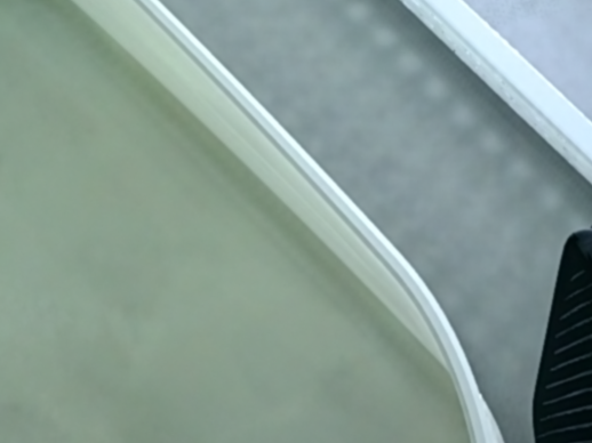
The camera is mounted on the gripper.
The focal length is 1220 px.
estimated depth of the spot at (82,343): 31 cm
